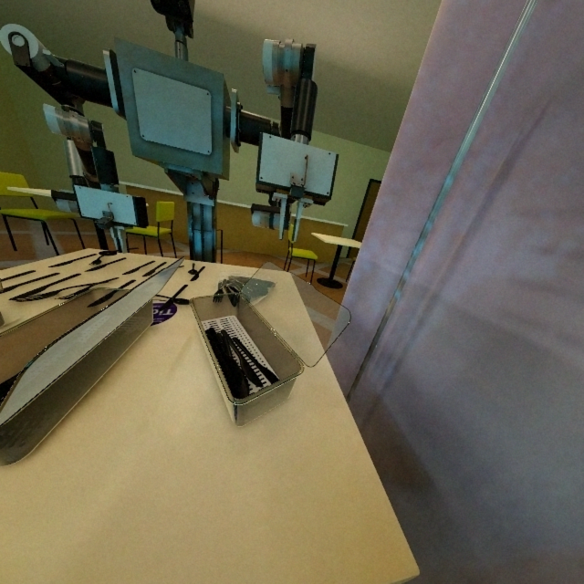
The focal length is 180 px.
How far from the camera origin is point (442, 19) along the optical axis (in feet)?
1.541

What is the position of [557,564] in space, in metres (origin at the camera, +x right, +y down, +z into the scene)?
(0.366, 0.376, 0.246)

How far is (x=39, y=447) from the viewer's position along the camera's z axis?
0.184 m

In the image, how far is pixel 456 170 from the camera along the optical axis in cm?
34.2

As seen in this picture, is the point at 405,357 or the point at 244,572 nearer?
the point at 244,572

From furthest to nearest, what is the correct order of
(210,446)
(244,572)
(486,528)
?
(486,528), (210,446), (244,572)

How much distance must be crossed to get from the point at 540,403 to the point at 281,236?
1.626 ft

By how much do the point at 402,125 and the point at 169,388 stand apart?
3.031 feet

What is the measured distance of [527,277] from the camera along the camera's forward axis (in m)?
0.284

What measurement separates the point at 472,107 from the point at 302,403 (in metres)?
0.688

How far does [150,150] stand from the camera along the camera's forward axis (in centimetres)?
62.2

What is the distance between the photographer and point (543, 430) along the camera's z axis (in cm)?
26.0

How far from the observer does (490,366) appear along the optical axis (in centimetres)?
31.9

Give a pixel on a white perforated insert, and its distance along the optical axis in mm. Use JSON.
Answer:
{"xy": [217, 323], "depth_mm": 400}

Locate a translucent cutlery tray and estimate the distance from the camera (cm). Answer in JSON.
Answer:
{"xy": [44, 343], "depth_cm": 26.3}

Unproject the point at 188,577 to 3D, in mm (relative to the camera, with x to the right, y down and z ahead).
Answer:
(-79, 218, 136)

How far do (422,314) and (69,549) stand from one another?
608mm

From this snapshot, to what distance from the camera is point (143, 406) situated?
0.235 meters

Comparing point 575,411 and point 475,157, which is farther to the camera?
point 475,157
